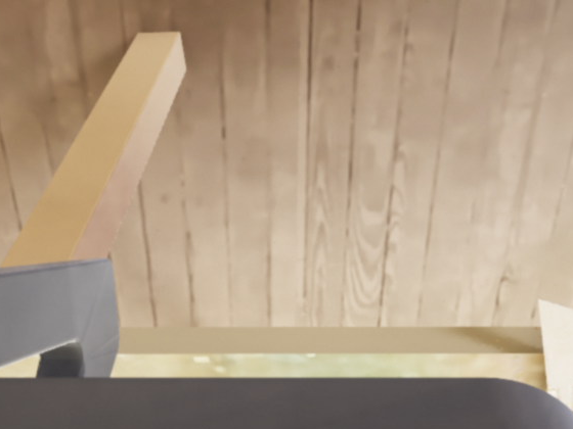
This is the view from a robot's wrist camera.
Relative to the camera, is the point at (x=421, y=297) nearer than the point at (x=312, y=31)?
No.
Would you say the point at (x=102, y=356) or the point at (x=25, y=121) is farther from the camera?
the point at (x=25, y=121)
How far is the point at (x=292, y=287) to the point at (x=559, y=246)?
Somewhere around 45 cm.
How far apart, point to point, are the point at (x=25, y=121) and the point at (x=382, y=188)?
Approximately 54 cm.
What's the z-distance of the point at (x=382, y=188) from the camera?
About 125 cm.
